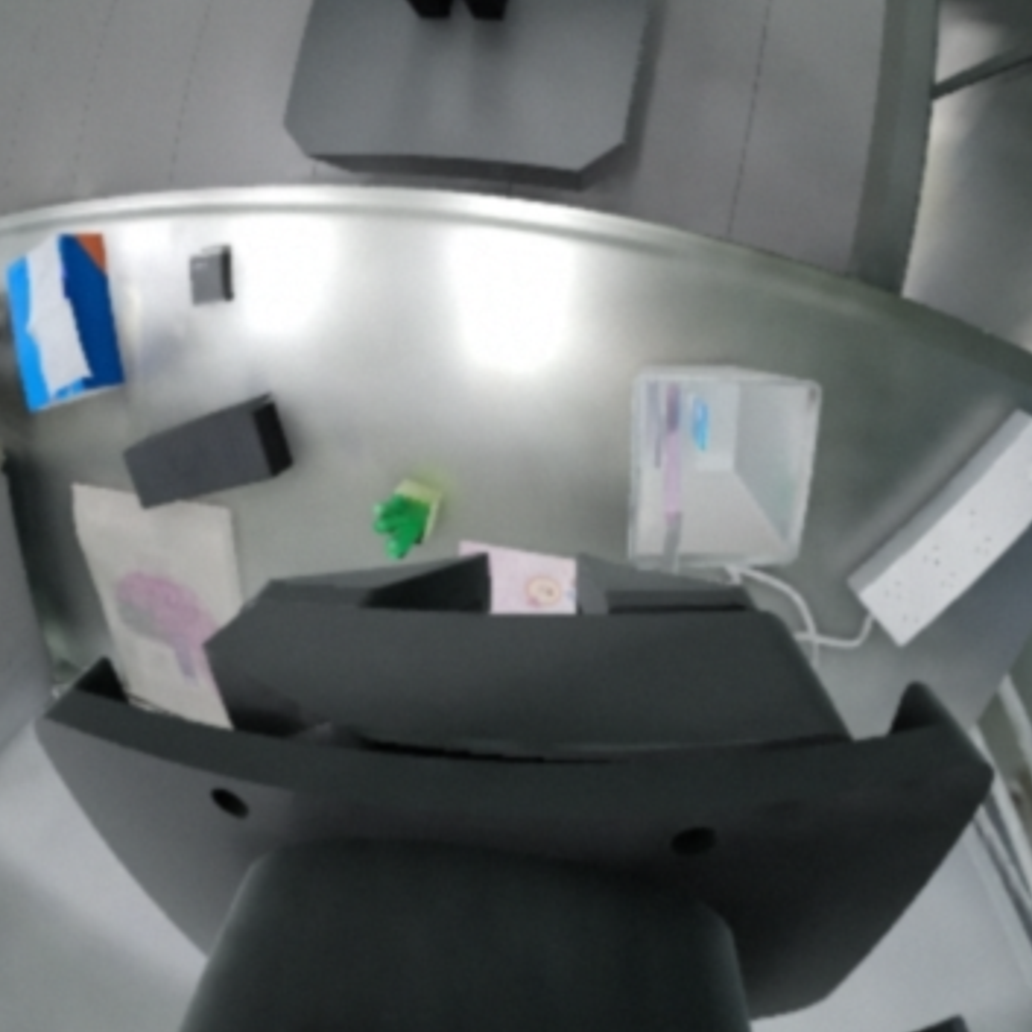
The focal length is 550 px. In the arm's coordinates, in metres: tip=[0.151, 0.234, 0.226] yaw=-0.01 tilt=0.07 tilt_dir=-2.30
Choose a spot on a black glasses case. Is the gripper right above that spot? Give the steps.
Black glasses case: at (226, 437)
Going straight down, the gripper lands at: (573, 395)
Offset right in the picture ≈ -0.246 m
Offset up in the picture ≈ -0.015 m
Picture right, in the arm's axes = (cos(yaw), sin(yaw)) = (cos(-0.01), sin(-0.01)) = (1.000, -0.010)
Picture up, in the arm's axes = (-sin(yaw), cos(yaw)) = (0.010, 1.000)
Move = offset right · picture right + offset up · picture up = -0.246 · (1.000, -0.010) + (-0.015) · (0.010, 1.000) = (-0.246, -0.013) m
Target = tip + move = (0.151, 0.234) + (-0.246, -0.013) = (-0.095, 0.221) m
Distance to move = √((-0.246)² + (-0.013)²) = 0.246 m
Lined up (within 0.02 m)? 0.246 ≥ 0.02, so no
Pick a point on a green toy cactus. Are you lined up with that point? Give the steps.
Green toy cactus: at (422, 507)
Going straight down, the gripper lands at: (573, 395)
Offset right in the picture ≈ -0.098 m
Offset up in the picture ≈ -0.068 m
Picture right, in the arm's axes = (cos(yaw), sin(yaw)) = (cos(-0.01), sin(-0.01)) = (1.000, -0.010)
Picture up, in the arm's axes = (-sin(yaw), cos(yaw)) = (0.010, 1.000)
Move = offset right · picture right + offset up · picture up = -0.098 · (1.000, -0.010) + (-0.068) · (0.010, 1.000) = (-0.099, -0.067) m
Target = tip + move = (0.151, 0.234) + (-0.099, -0.067) = (0.052, 0.167) m
Distance to move = √((-0.099)² + (-0.067)²) = 0.120 m
Lined up (within 0.02 m)? 0.120 ≥ 0.02, so no
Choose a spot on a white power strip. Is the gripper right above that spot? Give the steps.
White power strip: at (928, 556)
Going straight down, the gripper lands at: (573, 395)
Offset right in the picture ≈ 0.267 m
Offset up in the picture ≈ -0.103 m
Picture right, in the arm's axes = (cos(yaw), sin(yaw)) = (cos(-0.01), sin(-0.01)) = (1.000, -0.010)
Picture up, in the arm's axes = (-sin(yaw), cos(yaw)) = (0.010, 1.000)
Move = offset right · picture right + offset up · picture up = 0.267 · (1.000, -0.010) + (-0.103) · (0.010, 1.000) = (0.266, -0.106) m
Target = tip + move = (0.151, 0.234) + (0.266, -0.106) = (0.417, 0.128) m
Distance to move = √(0.266² + (-0.106)²) = 0.286 m
Lined up (within 0.02 m)? 0.286 ≥ 0.02, so no
